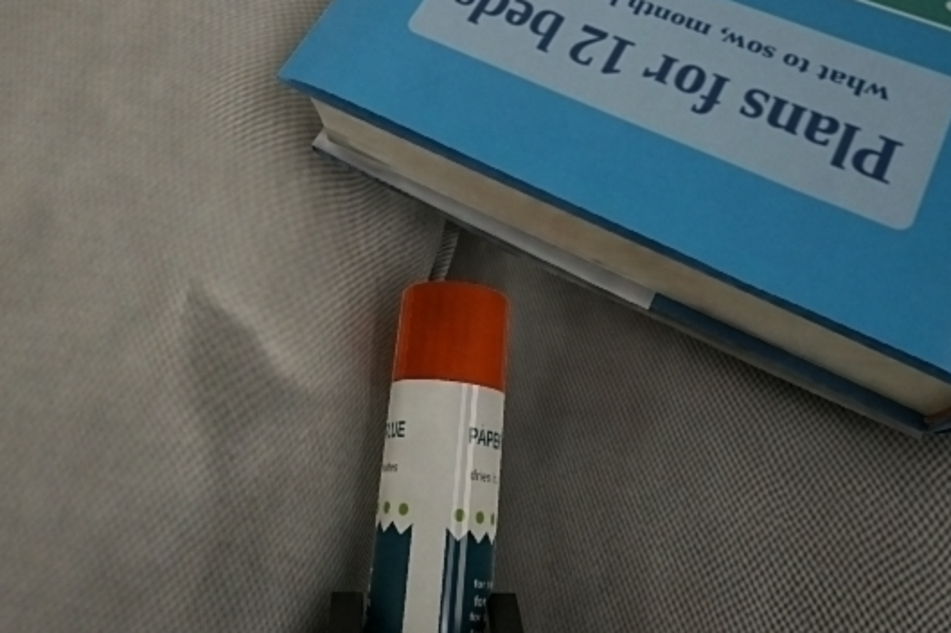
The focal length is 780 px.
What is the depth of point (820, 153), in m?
0.160
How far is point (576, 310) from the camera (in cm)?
22.9
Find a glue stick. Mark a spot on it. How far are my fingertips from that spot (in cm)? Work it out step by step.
Where the fingertips would meet: pixel (425, 632), depth ≈ 16.8 cm
Glue stick: pixel (414, 576), depth ≈ 15.8 cm
Ahead = object depth − fingertip depth = 15.8 − 16.8 = -1.0 cm
Right of the fingertips ≈ -0.2 cm
Down from the fingertips ≈ -1.7 cm
Total distance = √(ahead² + right² + down²) = √((-1.0)² + (-0.2)² + (-1.7)²) = 2.0 cm
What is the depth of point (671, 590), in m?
0.183
